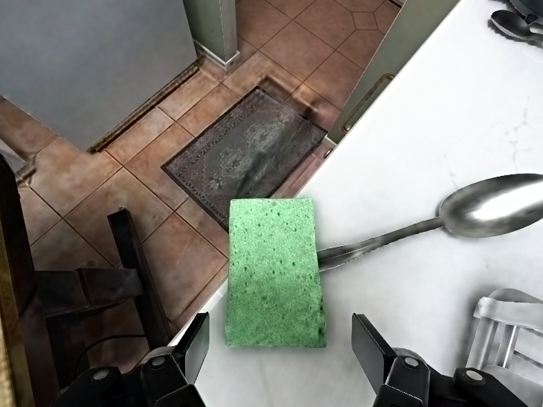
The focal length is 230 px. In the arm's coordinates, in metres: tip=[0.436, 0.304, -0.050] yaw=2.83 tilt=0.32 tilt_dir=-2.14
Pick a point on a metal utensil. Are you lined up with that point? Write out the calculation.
Metal utensil: at (475, 217)
Where the gripper would land: (274, 313)
Error right in the image ≈ 0.182 m
Error up in the image ≈ 0.075 m
Image right, in the arm's axes = (cos(yaw), sin(yaw)) = (cos(2.83), sin(2.83)) = (-0.952, 0.307)
Image up, in the arm's axes = (-sin(yaw), cos(yaw)) = (-0.307, -0.952)
Move = error right × image right + error up × image up = 0.182 × (-0.952, 0.307) + 0.075 × (-0.307, -0.952) = (-0.196, -0.016) m
Goal = tip + move = (0.436, 0.304) + (-0.196, -0.016) = (0.240, 0.288) m
Length of the move = √((-0.196)² + (-0.016)²) = 0.197 m
Lined up (within 0.02 m)? 0.197 ≥ 0.02, so no
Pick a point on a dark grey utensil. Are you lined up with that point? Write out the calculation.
Dark grey utensil: at (523, 32)
Where the gripper would land: (274, 313)
Error right in the image ≈ 0.307 m
Error up in the image ≈ 0.310 m
Image right, in the arm's axes = (cos(yaw), sin(yaw)) = (cos(2.83), sin(2.83)) = (-0.952, 0.307)
Image up, in the arm's axes = (-sin(yaw), cos(yaw)) = (-0.307, -0.952)
Move = error right × image right + error up × image up = 0.307 × (-0.952, 0.307) + 0.310 × (-0.307, -0.952) = (-0.387, -0.201) m
Goal = tip + move = (0.436, 0.304) + (-0.387, -0.201) = (0.049, 0.103) m
Length of the move = √((-0.387)² + (-0.201)²) = 0.436 m
Lined up (within 0.02 m)? 0.436 ≥ 0.02, so no
